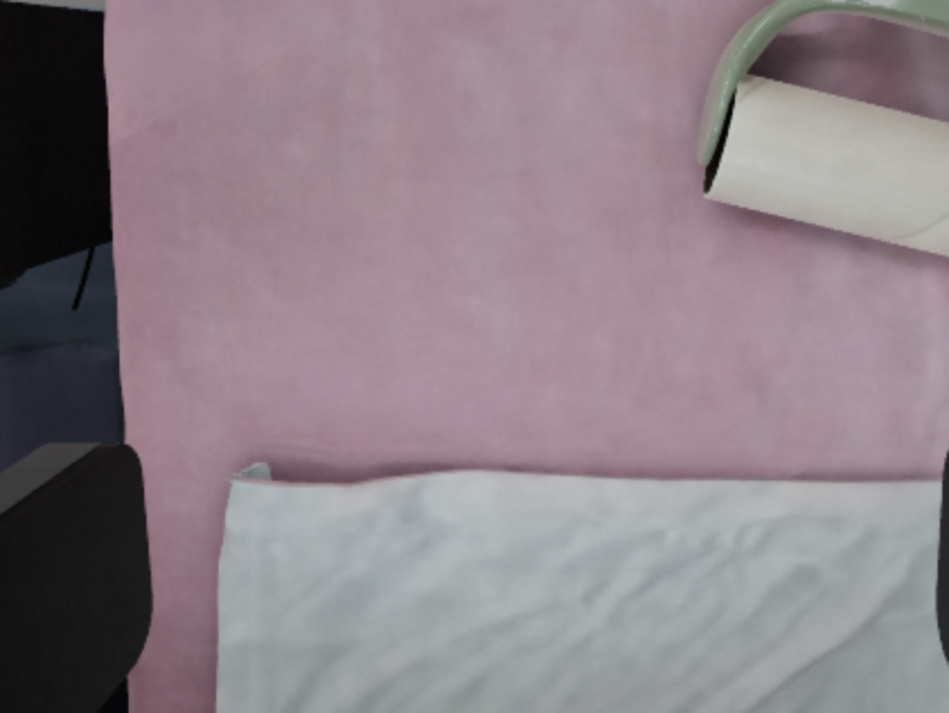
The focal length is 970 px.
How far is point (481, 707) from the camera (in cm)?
39.2
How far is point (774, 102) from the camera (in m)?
0.314
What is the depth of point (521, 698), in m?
0.390
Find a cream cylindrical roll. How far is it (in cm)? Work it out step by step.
Pixel: (848, 168)
Endpoints: (853, 234), (884, 108)
Apparent span = sqrt((884 - 853)^2 + (234 - 108)^2) = 130 px
True span ≈ 4.3 cm
Depth = focal length * true span / apparent span = 970 * 4.3 / 130 = 32.1 cm
